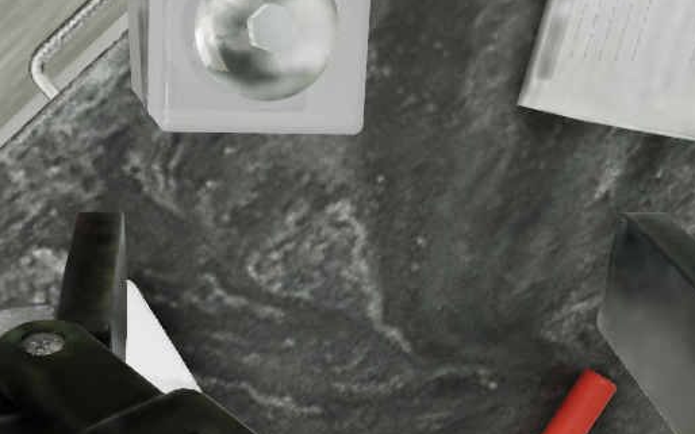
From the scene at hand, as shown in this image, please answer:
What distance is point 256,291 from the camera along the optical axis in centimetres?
38.0

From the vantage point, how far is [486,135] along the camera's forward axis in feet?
1.29

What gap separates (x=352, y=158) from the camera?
14.98 inches

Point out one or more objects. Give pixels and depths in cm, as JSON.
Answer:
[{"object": "translucent grey container", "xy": [303, 23], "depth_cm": 21.1}, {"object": "red marker", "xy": [573, 419], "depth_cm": 41.0}]

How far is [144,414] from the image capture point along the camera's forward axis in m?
0.10

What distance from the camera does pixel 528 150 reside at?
15.65 inches

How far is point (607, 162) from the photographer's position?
1.334ft

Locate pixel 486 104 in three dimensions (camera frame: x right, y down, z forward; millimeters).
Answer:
(50, -42, 390)

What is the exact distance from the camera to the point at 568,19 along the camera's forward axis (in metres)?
0.37

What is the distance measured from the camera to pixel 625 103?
0.32 m

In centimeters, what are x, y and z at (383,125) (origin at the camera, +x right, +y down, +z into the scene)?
(1.2, -3.4, 38.1)
